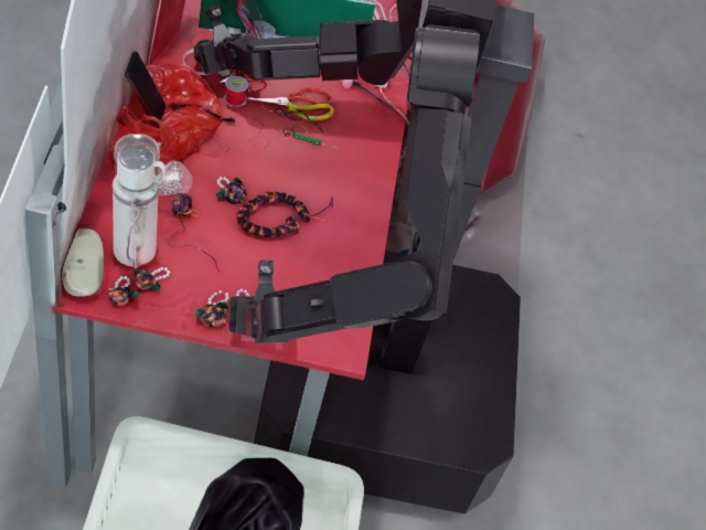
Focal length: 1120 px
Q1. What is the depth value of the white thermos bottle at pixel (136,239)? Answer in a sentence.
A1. The white thermos bottle at pixel (136,239) appears at a camera distance of 2.15 m.

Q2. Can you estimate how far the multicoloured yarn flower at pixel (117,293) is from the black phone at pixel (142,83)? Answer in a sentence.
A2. The distance separating the black phone at pixel (142,83) and the multicoloured yarn flower at pixel (117,293) is roughly 0.51 m.

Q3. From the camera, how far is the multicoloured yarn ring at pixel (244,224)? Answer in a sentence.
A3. The depth of the multicoloured yarn ring at pixel (244,224) is 2.31 m.

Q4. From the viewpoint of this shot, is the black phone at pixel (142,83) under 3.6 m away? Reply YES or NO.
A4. YES

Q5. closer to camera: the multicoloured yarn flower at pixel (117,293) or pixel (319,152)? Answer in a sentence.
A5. Comparing how far the multicoloured yarn flower at pixel (117,293) and pixel (319,152) are from the camera, the nearer is the multicoloured yarn flower at pixel (117,293).

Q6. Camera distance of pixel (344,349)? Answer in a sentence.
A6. From where the picture was taken, pixel (344,349) is about 2.18 m away.

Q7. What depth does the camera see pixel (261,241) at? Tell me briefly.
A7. Pixel (261,241) lies at roughly 2.31 m from the camera.

